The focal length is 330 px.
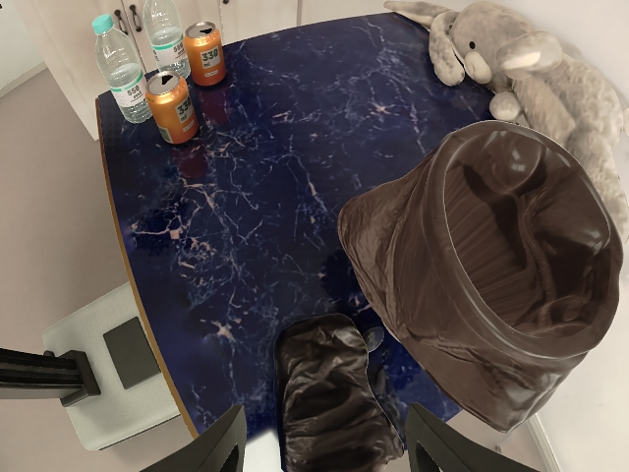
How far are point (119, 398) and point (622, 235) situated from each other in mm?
1278

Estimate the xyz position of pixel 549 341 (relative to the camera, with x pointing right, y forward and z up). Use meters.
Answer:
(0.158, 0.172, -0.071)

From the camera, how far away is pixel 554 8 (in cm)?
44.0

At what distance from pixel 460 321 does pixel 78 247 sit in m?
1.513

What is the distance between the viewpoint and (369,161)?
1.686 ft

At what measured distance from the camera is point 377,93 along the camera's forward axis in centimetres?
58.0

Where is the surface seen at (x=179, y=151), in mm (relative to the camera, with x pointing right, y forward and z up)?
(-223, 496, 139)

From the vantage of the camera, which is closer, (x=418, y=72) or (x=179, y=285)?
(x=179, y=285)

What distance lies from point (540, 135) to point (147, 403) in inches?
43.73

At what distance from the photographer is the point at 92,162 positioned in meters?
1.356

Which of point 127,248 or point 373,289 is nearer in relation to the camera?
point 373,289

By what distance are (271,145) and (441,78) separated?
40.4cm

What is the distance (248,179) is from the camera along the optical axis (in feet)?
1.589

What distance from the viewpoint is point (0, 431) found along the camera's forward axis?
80.2 cm

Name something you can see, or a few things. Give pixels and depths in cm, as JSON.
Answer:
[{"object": "orange can", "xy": [163, 91], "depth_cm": 40.1}, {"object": "clear bottle", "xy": [126, 67], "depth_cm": 39.9}, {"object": "black bag", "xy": [307, 396], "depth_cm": 34.2}]

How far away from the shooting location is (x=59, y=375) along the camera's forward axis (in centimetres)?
66.5

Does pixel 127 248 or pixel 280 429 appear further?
pixel 127 248

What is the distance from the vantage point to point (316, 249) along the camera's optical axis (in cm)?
45.0
